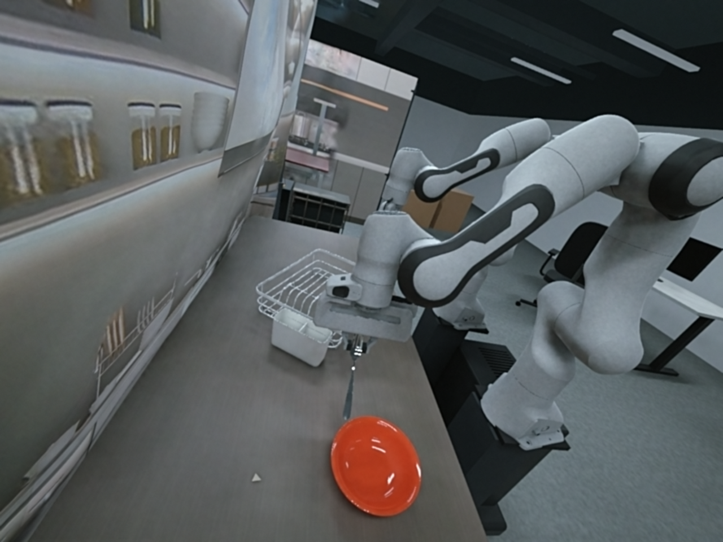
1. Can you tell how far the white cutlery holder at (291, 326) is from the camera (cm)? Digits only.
78.9
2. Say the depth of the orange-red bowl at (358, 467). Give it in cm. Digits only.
56.0
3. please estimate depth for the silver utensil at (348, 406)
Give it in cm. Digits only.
55.5
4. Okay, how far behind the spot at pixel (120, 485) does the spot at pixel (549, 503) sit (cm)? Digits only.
93.2
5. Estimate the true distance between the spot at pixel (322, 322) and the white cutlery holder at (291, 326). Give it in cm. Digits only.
25.6
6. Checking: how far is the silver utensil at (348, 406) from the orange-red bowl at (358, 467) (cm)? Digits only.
12.2
